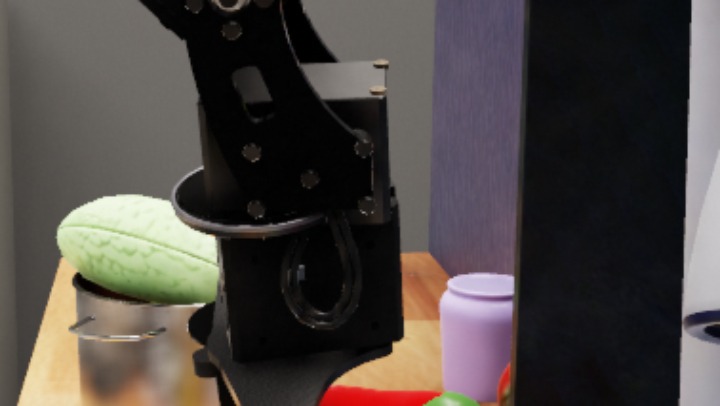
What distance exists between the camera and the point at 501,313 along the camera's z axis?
2.129 ft

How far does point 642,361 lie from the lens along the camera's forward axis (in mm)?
560

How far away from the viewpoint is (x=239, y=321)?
14.18 inches

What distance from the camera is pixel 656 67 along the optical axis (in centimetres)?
53.8

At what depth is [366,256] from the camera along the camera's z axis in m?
0.359

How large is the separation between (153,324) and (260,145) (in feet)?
0.822

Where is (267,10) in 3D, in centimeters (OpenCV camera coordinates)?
(-2.1, -4.4, 32.0)

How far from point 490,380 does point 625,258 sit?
0.129 metres

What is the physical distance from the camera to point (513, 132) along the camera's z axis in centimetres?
73.6

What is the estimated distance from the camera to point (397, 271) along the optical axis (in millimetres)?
363

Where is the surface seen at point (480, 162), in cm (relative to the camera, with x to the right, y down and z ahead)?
(7.0, -2.3, 81.1)

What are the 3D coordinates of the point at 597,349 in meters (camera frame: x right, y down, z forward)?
(0.094, 0.058, 0.557)

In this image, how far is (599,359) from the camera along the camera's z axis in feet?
1.829

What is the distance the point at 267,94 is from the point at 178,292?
24.6 centimetres

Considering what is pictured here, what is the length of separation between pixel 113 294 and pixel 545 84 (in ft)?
0.765

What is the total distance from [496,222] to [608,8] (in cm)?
25.9

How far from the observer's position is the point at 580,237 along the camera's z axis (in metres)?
0.547
